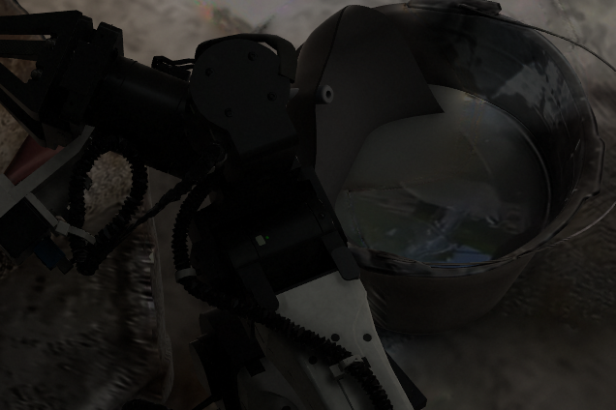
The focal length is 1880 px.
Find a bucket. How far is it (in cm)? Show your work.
Pixel: (458, 210)
Edges: (451, 330), (510, 17)
Apparent size = sqrt((510 - 451)**2 + (330 - 17)**2) = 319 px
True size ~ 30.0 cm
Distance = focal length * true size / apparent size = 1880 * 30.0 / 319 = 176.8 cm
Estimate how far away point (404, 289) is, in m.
1.683
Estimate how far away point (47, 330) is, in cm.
152.2
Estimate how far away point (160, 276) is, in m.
1.606
